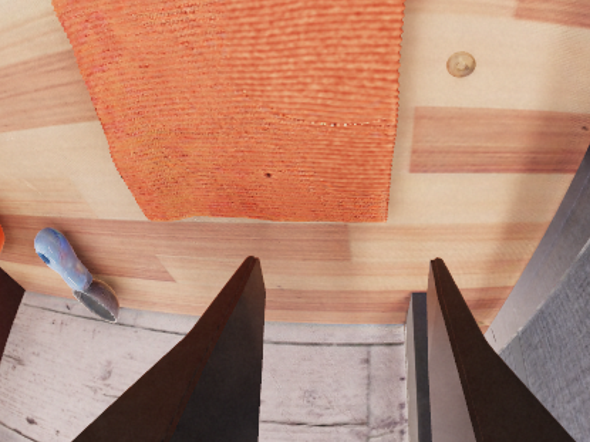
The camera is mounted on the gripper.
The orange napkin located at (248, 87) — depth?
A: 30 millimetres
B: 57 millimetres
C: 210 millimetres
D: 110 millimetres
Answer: D: 110 millimetres
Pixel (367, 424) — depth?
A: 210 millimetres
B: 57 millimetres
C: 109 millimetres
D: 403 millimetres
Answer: A: 210 millimetres
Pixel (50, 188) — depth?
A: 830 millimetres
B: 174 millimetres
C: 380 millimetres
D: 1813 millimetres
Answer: B: 174 millimetres
